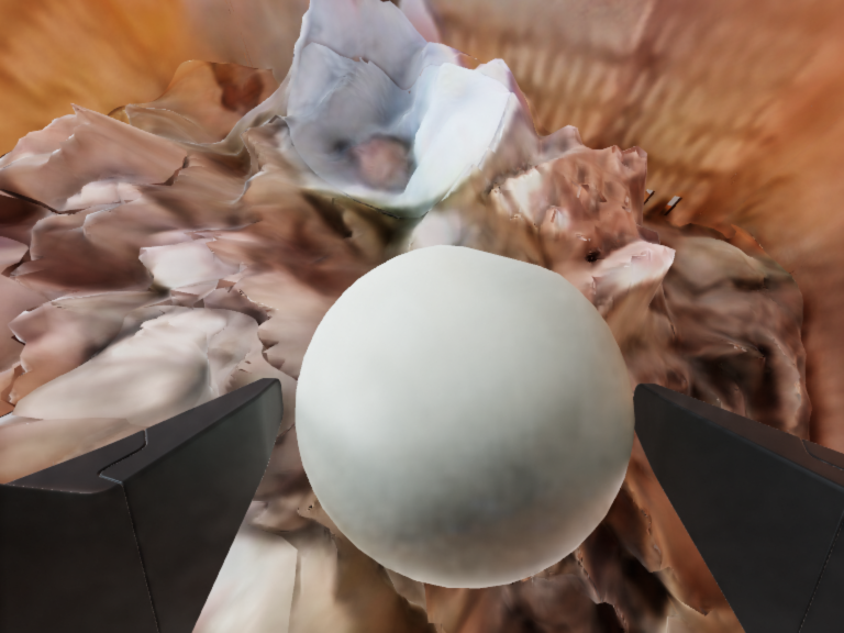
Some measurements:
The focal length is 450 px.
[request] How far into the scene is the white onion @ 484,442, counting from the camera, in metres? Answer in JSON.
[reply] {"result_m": 0.07}
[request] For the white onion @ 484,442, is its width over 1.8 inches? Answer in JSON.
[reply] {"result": true}
